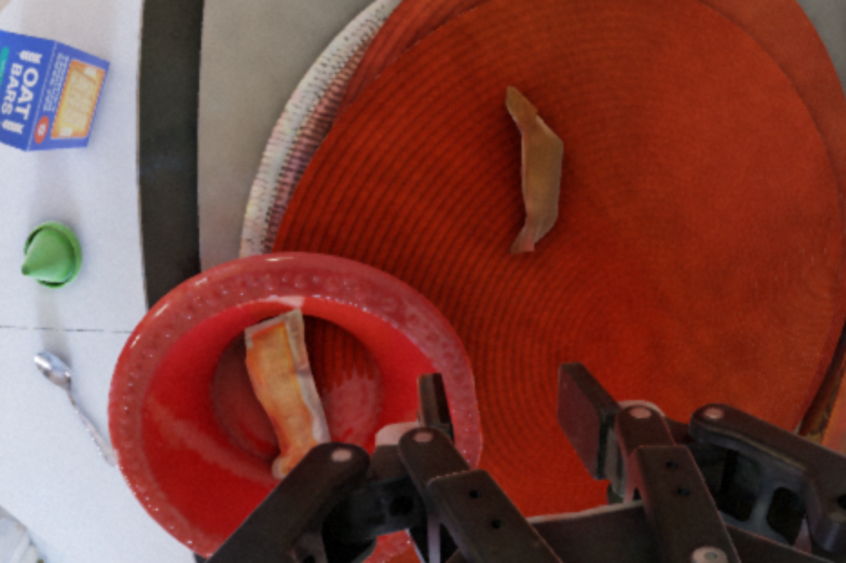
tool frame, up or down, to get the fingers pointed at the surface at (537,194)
up
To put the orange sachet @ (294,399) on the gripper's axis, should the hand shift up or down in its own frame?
down
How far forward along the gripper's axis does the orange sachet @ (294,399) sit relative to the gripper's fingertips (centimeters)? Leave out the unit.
6.0
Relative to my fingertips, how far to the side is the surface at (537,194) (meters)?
0.027 right
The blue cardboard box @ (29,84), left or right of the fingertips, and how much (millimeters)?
316 left
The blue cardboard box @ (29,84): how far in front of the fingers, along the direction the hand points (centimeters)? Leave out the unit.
21.1
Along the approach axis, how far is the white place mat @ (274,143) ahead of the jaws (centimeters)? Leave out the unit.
7.7
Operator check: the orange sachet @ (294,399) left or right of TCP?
left
